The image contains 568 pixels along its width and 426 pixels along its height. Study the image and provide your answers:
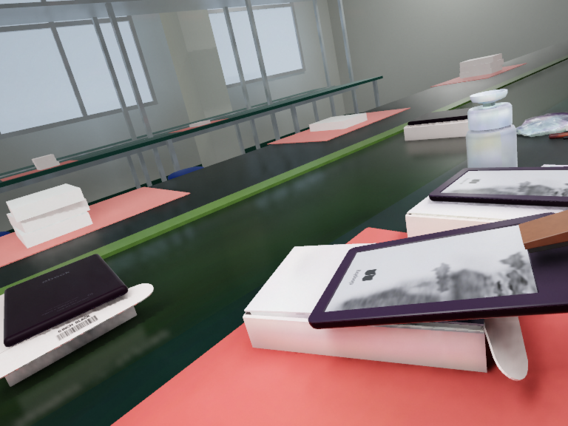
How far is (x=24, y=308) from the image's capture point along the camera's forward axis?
394 millimetres

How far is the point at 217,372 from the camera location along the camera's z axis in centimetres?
30.4

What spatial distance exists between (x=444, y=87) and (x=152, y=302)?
6.424 ft

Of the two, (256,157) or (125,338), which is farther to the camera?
(256,157)

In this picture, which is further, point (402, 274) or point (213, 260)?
point (213, 260)

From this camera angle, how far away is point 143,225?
0.763 meters

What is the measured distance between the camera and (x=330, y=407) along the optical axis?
25.0 cm

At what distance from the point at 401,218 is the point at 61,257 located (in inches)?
22.94

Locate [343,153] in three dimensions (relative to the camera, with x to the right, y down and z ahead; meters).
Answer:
(0.147, -0.148, 0.972)

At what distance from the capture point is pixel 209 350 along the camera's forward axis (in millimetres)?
333

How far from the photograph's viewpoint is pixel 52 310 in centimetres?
37.6

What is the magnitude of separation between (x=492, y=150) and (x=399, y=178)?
204 millimetres

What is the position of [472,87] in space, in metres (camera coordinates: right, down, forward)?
(0.819, -0.545, 1.719)

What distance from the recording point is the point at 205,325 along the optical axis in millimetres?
375

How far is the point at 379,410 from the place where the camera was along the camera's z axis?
242 mm

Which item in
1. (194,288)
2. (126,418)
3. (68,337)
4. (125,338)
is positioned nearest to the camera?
(126,418)

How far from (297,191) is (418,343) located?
20.47 inches

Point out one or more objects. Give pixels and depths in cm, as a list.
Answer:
- white box (115, 314): 38.1 cm
- white bottle (493, 130): 49.7 cm
